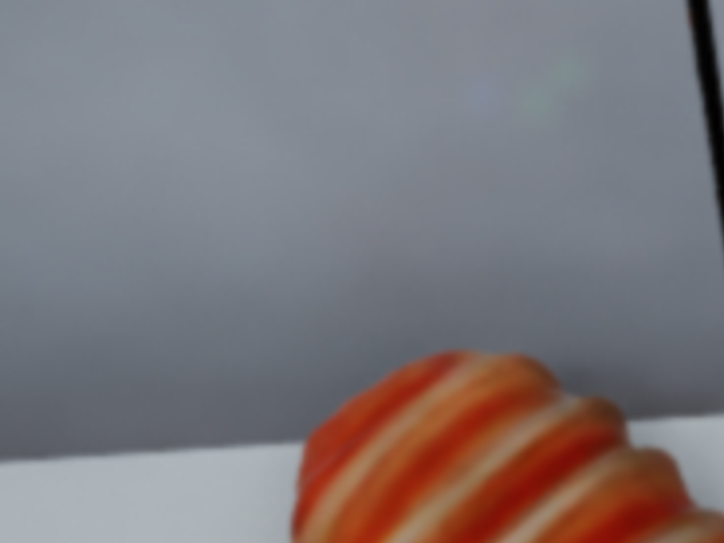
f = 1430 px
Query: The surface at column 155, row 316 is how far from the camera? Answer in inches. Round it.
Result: ~14 inches
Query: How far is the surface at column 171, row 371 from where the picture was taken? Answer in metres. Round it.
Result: ~0.36 metres
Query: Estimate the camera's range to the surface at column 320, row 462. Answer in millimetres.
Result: ~279 millimetres
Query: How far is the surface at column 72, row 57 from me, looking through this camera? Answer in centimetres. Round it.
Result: ~29 centimetres
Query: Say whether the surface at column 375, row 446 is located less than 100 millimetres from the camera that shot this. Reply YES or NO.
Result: NO
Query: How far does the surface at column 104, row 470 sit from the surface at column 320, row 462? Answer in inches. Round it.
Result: ~3 inches
